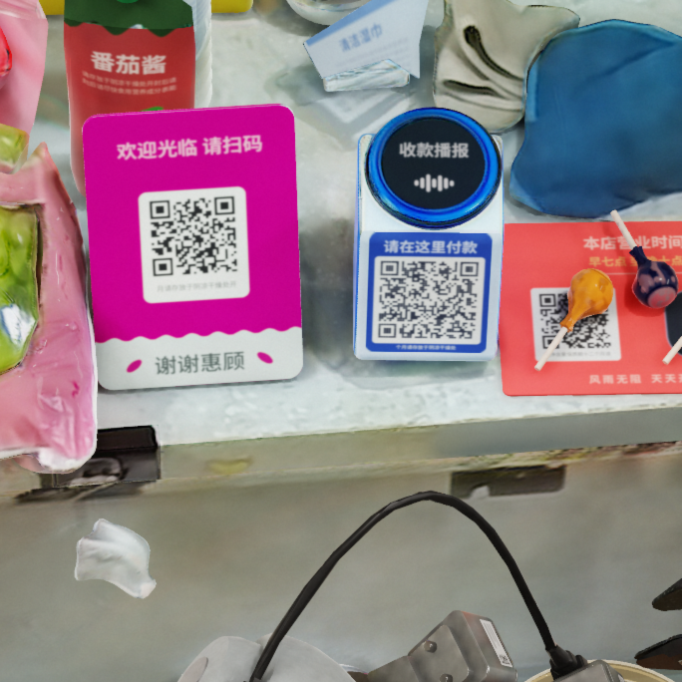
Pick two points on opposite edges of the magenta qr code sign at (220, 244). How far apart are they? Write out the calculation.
True size: about 11.4 cm
Opposite edges: (89, 252), (299, 240)
Size in the image = sqrt((299 - 89)^2 + (252 - 240)^2) = 210 px
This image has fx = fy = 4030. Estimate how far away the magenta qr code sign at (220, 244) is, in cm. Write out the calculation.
Depth = focal length * true size / size in the image = 4030 * 11.4 / 210 = 218.8 cm
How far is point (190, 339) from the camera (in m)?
2.218
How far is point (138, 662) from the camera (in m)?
2.426
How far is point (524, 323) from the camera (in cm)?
225.2
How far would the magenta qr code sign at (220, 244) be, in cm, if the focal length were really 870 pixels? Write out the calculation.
Depth = focal length * true size / size in the image = 870 * 11.4 / 210 = 47.2 cm
